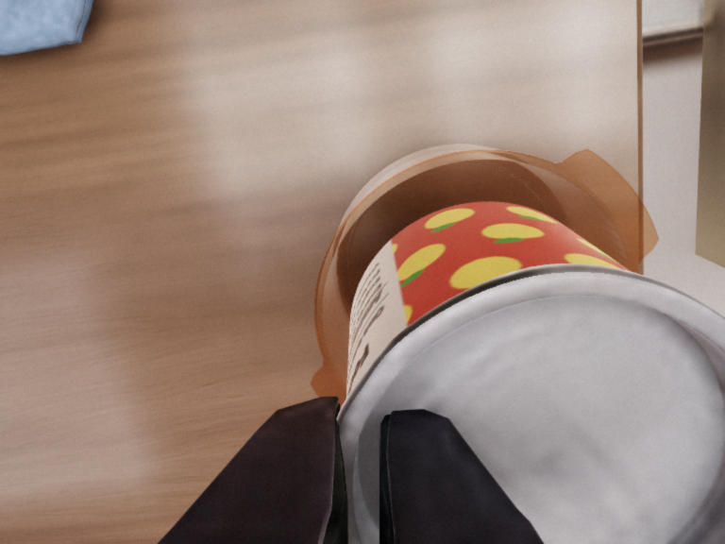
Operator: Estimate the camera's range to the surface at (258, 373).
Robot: 19.4 cm
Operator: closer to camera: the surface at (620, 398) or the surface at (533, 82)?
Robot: the surface at (620, 398)
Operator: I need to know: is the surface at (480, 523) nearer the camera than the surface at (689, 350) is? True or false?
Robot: true
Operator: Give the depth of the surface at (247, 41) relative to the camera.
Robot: 15.8 cm
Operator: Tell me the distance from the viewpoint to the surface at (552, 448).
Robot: 8.6 cm
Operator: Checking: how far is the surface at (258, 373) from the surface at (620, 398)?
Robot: 13.6 cm
